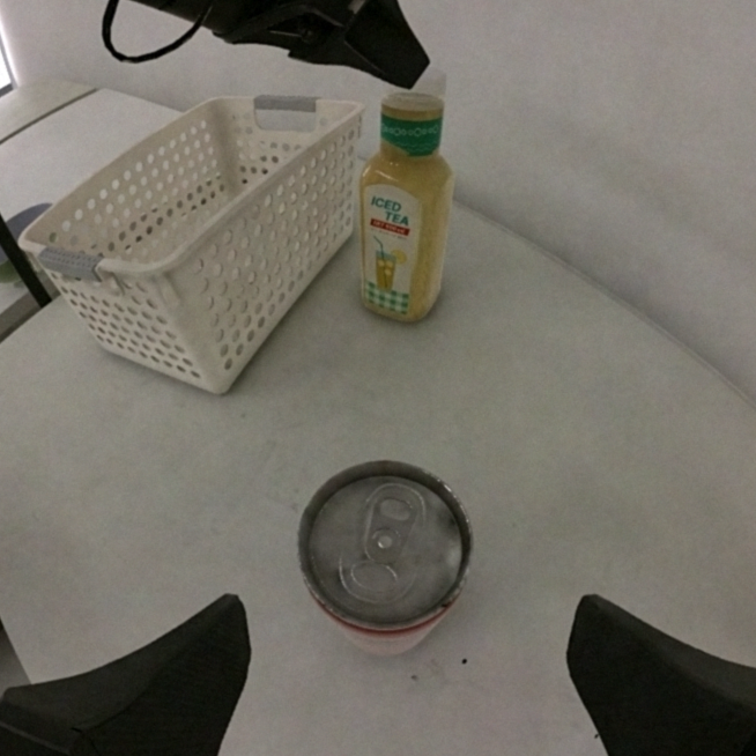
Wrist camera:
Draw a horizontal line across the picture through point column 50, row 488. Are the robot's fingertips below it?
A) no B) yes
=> B) yes
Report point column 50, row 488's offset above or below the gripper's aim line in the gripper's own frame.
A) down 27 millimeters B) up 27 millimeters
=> A) down 27 millimeters
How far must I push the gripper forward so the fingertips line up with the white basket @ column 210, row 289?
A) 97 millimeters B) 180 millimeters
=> B) 180 millimeters
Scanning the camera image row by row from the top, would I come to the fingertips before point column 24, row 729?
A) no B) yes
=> B) yes
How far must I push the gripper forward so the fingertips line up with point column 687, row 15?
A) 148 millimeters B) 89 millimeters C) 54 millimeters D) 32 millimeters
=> A) 148 millimeters
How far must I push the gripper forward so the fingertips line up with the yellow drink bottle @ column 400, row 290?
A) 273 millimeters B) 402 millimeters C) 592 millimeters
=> A) 273 millimeters
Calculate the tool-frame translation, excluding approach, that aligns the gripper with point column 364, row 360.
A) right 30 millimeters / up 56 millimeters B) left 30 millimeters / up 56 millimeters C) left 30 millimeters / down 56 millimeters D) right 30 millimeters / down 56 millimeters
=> B) left 30 millimeters / up 56 millimeters
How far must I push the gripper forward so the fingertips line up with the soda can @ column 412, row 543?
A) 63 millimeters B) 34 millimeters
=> B) 34 millimeters
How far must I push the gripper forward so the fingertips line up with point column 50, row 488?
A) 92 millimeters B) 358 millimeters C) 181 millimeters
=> C) 181 millimeters
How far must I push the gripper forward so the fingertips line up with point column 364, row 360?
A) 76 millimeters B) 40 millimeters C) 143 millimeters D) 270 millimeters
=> D) 270 millimeters
